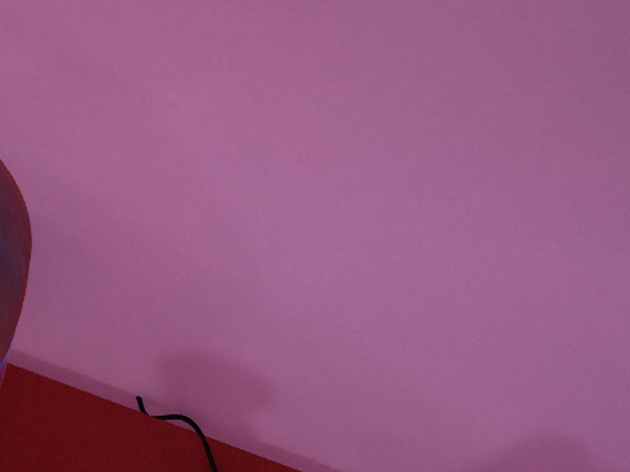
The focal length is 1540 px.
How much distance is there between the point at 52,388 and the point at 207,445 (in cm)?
11.3

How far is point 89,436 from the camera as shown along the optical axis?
1040 millimetres

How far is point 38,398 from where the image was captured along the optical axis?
1.043 metres

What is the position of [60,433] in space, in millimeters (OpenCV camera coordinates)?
(-171, 133, 1035)

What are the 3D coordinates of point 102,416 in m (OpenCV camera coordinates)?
(-0.145, 0.123, 1.050)

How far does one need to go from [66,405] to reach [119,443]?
0.045 meters

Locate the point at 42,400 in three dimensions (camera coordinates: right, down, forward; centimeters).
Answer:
(-18.5, 11.2, 104.3)

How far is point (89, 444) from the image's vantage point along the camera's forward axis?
3.404 ft

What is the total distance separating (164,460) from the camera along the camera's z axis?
1.047 metres

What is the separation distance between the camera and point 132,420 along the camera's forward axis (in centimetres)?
105.4

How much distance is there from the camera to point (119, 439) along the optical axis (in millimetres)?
1045

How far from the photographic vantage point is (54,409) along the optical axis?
1.042 meters

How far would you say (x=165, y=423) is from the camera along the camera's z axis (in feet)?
3.479

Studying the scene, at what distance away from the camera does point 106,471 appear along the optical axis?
1.032 m
